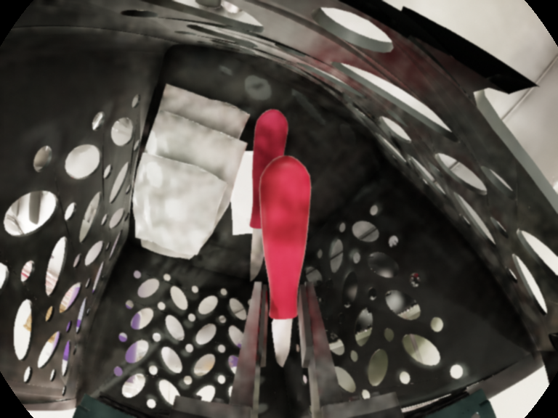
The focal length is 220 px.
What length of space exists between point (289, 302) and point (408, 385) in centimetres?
9.9

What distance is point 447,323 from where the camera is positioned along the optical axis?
0.090 meters

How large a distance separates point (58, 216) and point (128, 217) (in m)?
0.114

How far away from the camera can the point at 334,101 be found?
0.127 meters

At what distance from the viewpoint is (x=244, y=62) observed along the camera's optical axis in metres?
0.112

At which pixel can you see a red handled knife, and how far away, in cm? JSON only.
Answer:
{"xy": [287, 184], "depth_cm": 8.2}

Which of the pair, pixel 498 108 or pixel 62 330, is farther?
pixel 498 108

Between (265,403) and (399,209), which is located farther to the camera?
(265,403)

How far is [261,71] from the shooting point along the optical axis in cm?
11.7

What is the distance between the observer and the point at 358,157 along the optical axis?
0.543ft

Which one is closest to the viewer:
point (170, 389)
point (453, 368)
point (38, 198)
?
point (453, 368)

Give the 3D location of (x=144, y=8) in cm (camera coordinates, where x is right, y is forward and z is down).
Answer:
(-2.3, 2.2, -3.5)

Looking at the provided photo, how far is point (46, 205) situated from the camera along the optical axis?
6.28 inches

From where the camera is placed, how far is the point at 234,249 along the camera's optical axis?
0.226 metres

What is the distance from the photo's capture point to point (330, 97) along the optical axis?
0.124 m

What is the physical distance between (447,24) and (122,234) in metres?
0.321

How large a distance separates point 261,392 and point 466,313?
8.19 inches

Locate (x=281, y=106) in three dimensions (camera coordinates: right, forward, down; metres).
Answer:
(0.002, 0.134, -0.067)
